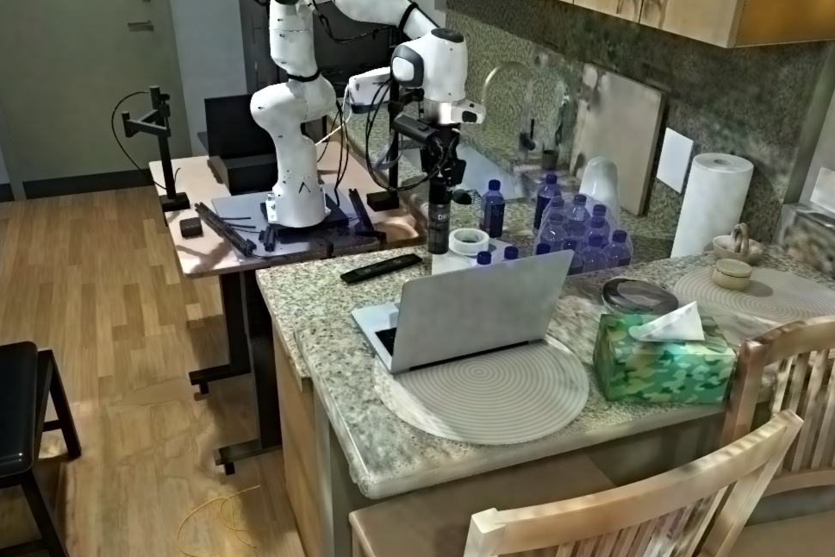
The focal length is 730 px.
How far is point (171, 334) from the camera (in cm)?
318.2
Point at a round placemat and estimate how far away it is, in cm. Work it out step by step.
Position in the image: (479, 414)
Opposite edges: (386, 406), (588, 381)
Size in pixels = √((588 − 386)² + (406 − 381)²) = 204 px
Actual size ≈ 36.0 cm
Distance from the camera = focal length × actual size ÷ size in pixels = 730 × 36.0 ÷ 204 = 128.8 cm
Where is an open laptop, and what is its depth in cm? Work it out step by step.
Position in the image: (532, 286)
Opposite edges: (363, 336), (560, 290)
Size in pixels = √((560 − 363)² + (336 − 290)²) = 202 px
Actual size ≈ 37.1 cm
Distance from the camera = focal length × actual size ÷ size in pixels = 730 × 37.1 ÷ 202 = 134.1 cm
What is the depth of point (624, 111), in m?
2.156
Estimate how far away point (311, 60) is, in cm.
188.3
